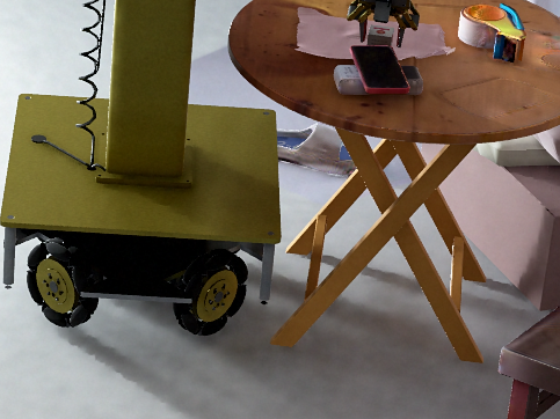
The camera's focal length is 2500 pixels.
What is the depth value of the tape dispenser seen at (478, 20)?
Roughly 4.54 m.
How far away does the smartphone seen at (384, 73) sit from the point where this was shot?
The camera is 4.34 m from the smartphone seen at (384, 73).
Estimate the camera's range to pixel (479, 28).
I'd estimate 4.54 m.
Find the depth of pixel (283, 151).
Approximately 5.27 m.
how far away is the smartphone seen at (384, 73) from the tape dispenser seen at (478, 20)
That's roughly 0.29 m.
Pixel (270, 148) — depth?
Roughly 4.73 m.
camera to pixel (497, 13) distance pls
Somewhere near 4.59 m.
